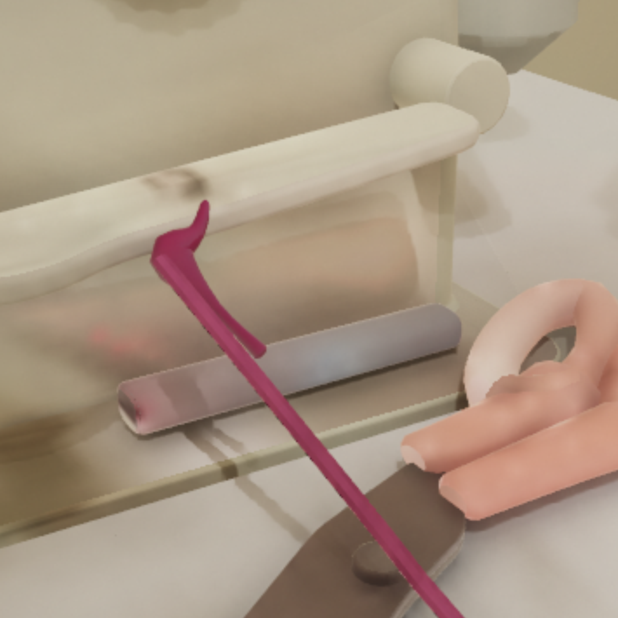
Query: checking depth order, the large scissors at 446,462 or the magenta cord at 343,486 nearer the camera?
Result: The magenta cord.
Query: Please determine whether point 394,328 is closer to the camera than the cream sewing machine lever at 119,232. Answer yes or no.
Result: No.
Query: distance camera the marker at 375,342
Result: About 11.0 inches.
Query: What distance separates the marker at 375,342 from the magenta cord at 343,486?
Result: About 3.5 inches.
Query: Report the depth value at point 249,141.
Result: About 10.4 inches.
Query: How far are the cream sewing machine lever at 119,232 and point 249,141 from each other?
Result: About 2.2 inches.
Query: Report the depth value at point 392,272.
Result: About 11.8 inches.
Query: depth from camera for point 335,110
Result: About 10.8 inches.
